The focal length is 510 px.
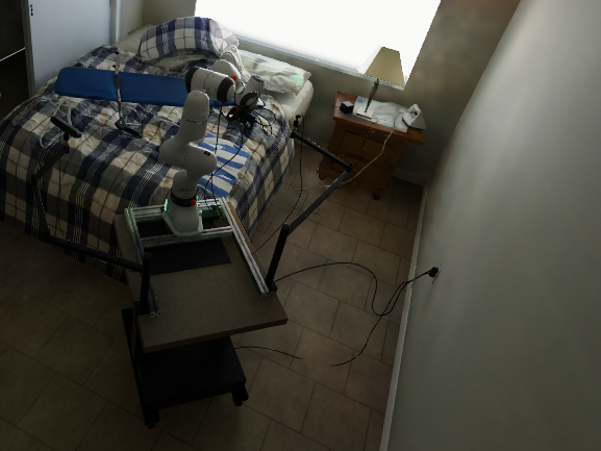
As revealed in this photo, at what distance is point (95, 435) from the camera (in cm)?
235.3

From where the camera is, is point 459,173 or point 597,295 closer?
point 597,295

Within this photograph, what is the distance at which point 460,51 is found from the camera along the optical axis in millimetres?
3690

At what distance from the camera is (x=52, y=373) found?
2480 millimetres

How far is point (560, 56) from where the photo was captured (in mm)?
2214

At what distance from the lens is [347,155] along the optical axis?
3.90 meters

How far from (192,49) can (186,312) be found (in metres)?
2.12

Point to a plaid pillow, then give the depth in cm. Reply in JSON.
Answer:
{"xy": [194, 31], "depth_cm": 339.5}

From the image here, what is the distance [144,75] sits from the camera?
3.34 meters

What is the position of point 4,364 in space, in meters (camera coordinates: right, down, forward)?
(-1.467, 0.693, 2.436)

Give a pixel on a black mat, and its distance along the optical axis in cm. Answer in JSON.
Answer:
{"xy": [178, 253], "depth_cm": 224.2}

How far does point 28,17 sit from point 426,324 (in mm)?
2818

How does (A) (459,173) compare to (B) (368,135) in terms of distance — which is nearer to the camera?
(A) (459,173)

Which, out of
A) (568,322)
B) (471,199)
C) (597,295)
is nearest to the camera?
(597,295)

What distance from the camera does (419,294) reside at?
3185 millimetres

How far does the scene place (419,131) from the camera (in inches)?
149.21

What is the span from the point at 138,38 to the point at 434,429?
128.90 inches

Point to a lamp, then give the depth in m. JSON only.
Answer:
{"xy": [382, 58], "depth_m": 3.433}

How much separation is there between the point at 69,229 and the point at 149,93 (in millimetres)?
1055

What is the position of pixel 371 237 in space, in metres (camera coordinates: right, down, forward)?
(0.474, 0.071, 3.817)
